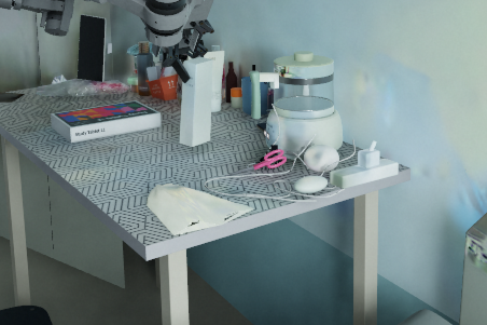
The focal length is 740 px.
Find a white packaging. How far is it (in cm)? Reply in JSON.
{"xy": [172, 211], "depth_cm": 141.9}
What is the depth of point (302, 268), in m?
2.100
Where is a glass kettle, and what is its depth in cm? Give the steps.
Pixel: (316, 86)
Edges: (252, 91), (333, 89)
Apparent span = √((333 − 252)² + (91 − 89)²) = 81 px
Physical span ≈ 19.3 cm
Distance from the camera = focal length × physical span / apparent span = 740 × 19.3 / 81 = 176.3 cm
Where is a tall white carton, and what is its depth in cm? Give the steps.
Pixel: (196, 93)
Edges: (194, 145), (197, 57)
Apparent span = √((197 − 194)² + (145 − 57)²) = 88 px
Physical span ≈ 21.5 cm
Distance from the camera = focal length × physical span / apparent span = 740 × 21.5 / 88 = 180.8 cm
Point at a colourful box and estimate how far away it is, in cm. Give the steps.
Pixel: (108, 123)
Edges: (54, 129), (160, 112)
Apparent span = √((160 − 54)² + (129 − 112)²) = 107 px
Physical span ≈ 29.1 cm
Distance from the camera = focal length × physical span / apparent span = 740 × 29.1 / 107 = 201.3 cm
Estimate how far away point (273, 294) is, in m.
2.264
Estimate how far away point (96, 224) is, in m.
2.698
